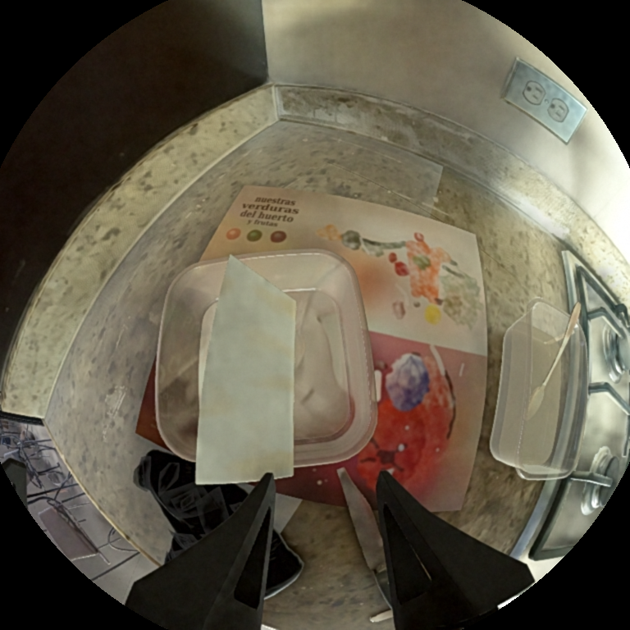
Could you tell me how far apart the metal spoon at (x=573, y=318) and the flat pale slab at (x=240, y=385) really are in cm?
29.5 cm
I'd like the distance from the camera to the flat pale slab at (x=240, y=385). Report lengths in cm.
12.4 cm
Depth of the metal spoon at (x=573, y=318) from the viewer in cm?
13.4 cm
Estimate how far from the lens the black-handled knife at (x=371, y=534) is. Report lengths in cm.
12.4 cm
Distance of the black-handled knife at (x=371, y=534) relative to the spot at (x=287, y=468) in cm?
10.5 cm
How big is the depth gap between the spot at (x=562, y=252) and the spot at (x=160, y=93) in cm?
8.4 cm
Which is nearer to the camera, would you say: the spot at (x=477, y=477) or the spot at (x=287, y=468)?
the spot at (x=287, y=468)
How far away from the viewer does the spot at (x=356, y=576) sit in cm?
11.1 cm
